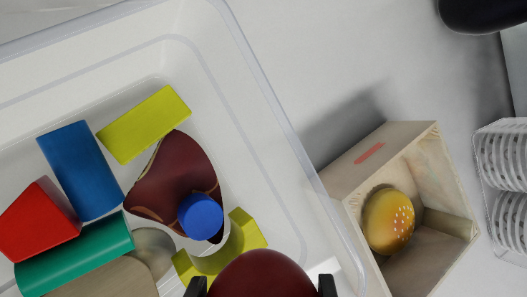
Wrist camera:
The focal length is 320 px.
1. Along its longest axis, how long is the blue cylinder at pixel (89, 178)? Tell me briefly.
The length of the blue cylinder at pixel (89, 178) is about 0.060 m.
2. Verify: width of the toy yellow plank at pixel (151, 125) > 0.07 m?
no
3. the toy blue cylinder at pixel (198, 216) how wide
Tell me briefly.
The toy blue cylinder at pixel (198, 216) is approximately 0.035 m in width.
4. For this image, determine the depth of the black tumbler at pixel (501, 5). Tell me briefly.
The black tumbler at pixel (501, 5) sits 0.339 m from the camera.
